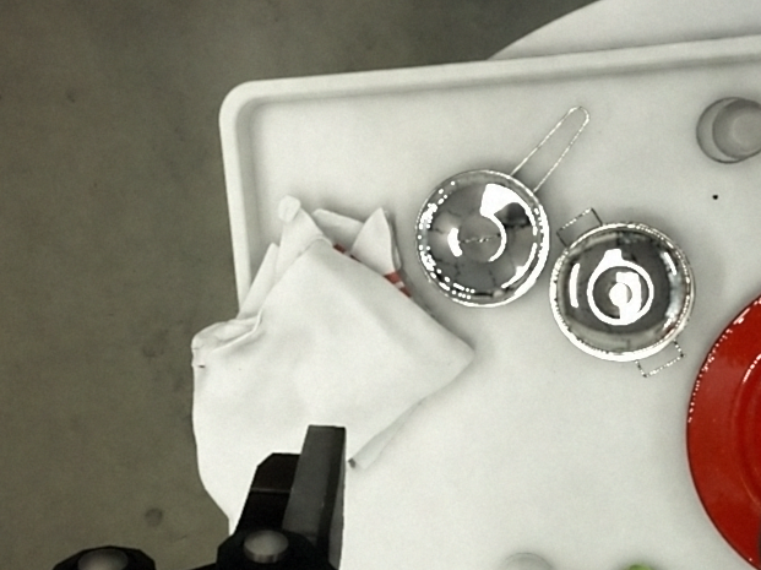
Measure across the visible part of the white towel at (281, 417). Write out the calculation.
True size ≈ 21.6 cm
Endpoints: (210, 495), (399, 290)
Size in the image = √((399 - 210)² + (495 - 290)²) = 279 px
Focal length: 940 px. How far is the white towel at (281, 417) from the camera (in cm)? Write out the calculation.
Distance from the camera = focal length × true size / size in the image = 940 × 21.6 / 279 = 72.8 cm
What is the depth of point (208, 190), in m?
1.529
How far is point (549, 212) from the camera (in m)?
0.702
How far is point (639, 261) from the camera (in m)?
0.648
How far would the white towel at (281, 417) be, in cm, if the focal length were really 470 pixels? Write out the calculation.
Distance from the camera = focal length × true size / size in the image = 470 × 21.6 / 279 = 36.4 cm
